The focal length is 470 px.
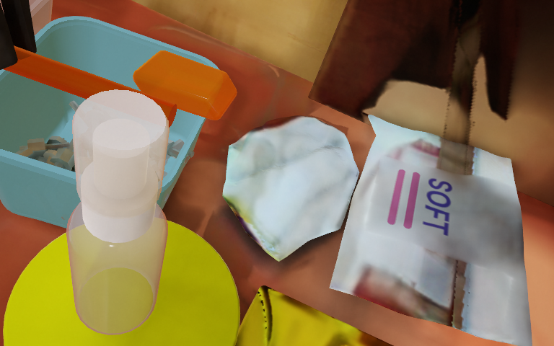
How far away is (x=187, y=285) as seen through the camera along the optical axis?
0.200m

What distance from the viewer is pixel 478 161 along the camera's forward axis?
34.6 centimetres

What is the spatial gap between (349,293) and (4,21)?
0.194 m

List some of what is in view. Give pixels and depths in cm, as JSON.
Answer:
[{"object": "translucent bottle", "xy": [105, 306], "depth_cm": 15.8}, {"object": "white soft packet", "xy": [459, 254], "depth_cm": 26.4}]

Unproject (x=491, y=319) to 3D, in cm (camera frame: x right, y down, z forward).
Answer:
(10.6, 7.3, 23.1)

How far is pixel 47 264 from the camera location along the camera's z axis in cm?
19.0

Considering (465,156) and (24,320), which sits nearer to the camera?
(24,320)

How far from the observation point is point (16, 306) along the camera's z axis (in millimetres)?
176

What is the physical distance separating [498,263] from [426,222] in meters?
0.045

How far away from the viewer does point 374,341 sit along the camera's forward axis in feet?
0.700

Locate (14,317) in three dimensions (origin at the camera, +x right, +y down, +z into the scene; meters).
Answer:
(-0.097, 0.054, 0.174)

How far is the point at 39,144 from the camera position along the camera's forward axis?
9.68 inches

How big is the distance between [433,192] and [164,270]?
184 mm

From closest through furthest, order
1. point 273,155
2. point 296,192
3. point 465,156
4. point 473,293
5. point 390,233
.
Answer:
1. point 473,293
2. point 390,233
3. point 296,192
4. point 273,155
5. point 465,156

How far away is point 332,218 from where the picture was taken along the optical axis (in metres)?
0.296

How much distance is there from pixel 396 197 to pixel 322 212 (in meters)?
0.047

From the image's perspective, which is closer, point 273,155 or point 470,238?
point 470,238

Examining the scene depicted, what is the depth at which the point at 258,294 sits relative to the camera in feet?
0.701
